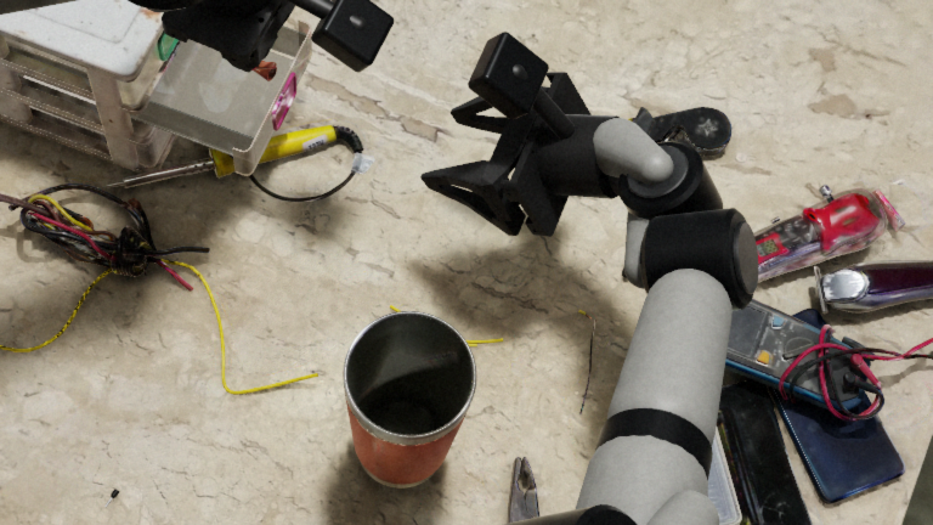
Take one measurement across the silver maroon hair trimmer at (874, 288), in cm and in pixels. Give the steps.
True span ≈ 3.8 cm
Edge pixels: (872, 261), (877, 309)
Apparent span = √((877 − 872)² + (309 − 261)²) = 48 px
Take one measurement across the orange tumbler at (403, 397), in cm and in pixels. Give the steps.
True span ≈ 8.5 cm
Edge pixels: (344, 368), (461, 425)
Apparent span = √((461 − 344)² + (425 − 368)²) = 130 px
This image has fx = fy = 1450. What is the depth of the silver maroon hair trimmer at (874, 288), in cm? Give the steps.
Depth = focal length × true span / apparent span = 1450 × 3.8 / 48 = 114.8 cm
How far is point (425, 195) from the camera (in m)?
1.178
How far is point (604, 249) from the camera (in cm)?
117.0
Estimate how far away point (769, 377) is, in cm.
109.9
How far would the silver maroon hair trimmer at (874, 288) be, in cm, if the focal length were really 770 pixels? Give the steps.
Depth = focal length × true span / apparent span = 770 × 3.8 / 48 = 61.0 cm
